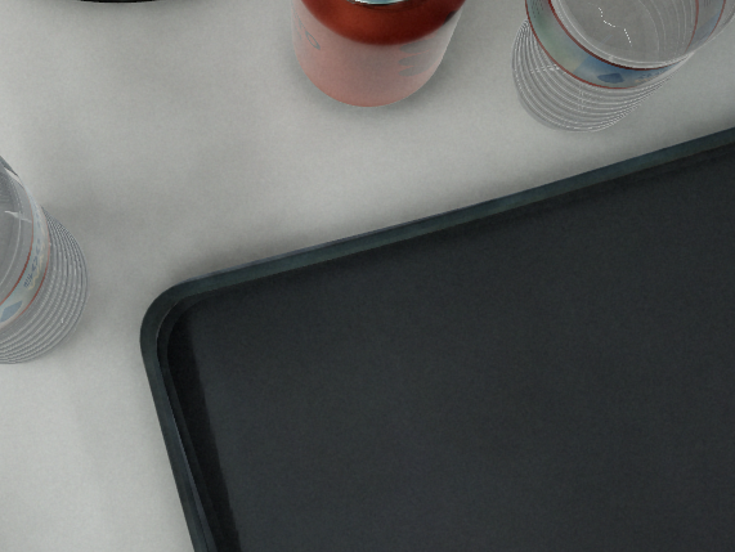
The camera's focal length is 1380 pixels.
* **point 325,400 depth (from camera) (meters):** 0.553
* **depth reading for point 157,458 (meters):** 0.552
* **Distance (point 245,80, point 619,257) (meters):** 0.170
